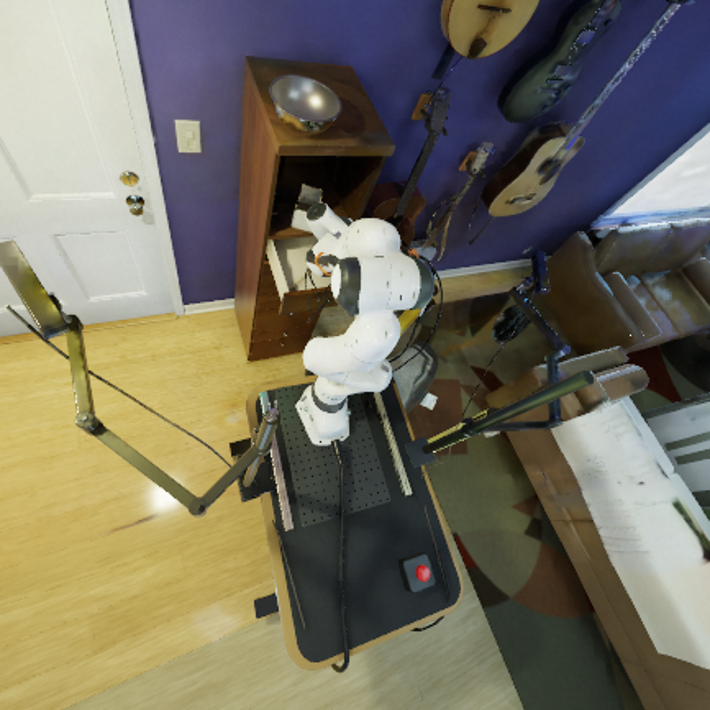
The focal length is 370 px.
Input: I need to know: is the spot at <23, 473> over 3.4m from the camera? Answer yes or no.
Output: no
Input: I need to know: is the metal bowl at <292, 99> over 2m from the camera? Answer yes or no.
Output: no
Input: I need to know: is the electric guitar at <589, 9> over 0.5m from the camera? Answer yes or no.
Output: yes
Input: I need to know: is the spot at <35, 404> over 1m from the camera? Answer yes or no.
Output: yes
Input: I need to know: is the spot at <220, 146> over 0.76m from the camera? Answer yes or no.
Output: yes
